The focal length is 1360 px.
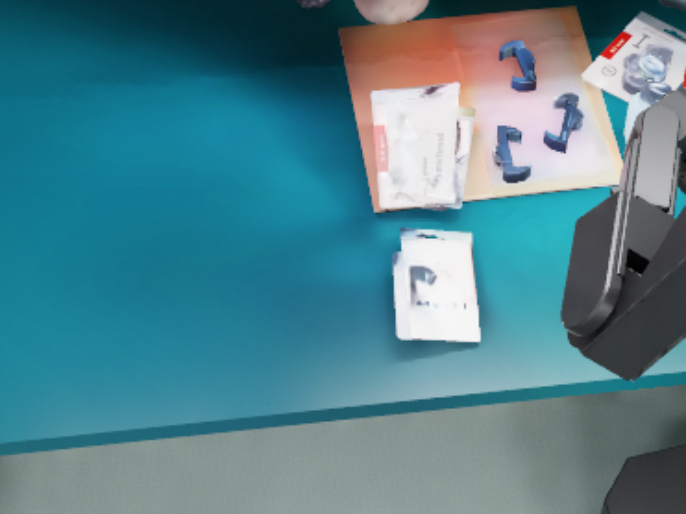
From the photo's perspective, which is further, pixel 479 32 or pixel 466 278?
pixel 479 32

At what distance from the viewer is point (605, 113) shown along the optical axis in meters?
1.953

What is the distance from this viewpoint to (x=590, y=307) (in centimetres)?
139.4

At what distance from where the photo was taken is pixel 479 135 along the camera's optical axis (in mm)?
1936

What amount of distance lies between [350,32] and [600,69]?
14.85 inches

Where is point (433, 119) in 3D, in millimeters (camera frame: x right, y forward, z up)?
(124, 1867, 188)

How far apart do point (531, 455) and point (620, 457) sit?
0.159m

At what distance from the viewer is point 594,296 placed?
139.9 cm

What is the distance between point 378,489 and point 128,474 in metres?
0.456

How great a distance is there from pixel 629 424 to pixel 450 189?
0.865 m

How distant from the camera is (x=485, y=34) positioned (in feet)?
6.730

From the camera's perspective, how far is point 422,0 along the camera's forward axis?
2.056 m

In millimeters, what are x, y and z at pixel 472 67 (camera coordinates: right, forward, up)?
(191, 2013, 279)

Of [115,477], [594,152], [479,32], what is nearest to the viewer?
[594,152]

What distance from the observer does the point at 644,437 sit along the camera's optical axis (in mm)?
2489

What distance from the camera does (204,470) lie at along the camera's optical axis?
248.4cm

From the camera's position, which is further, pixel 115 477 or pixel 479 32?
pixel 115 477
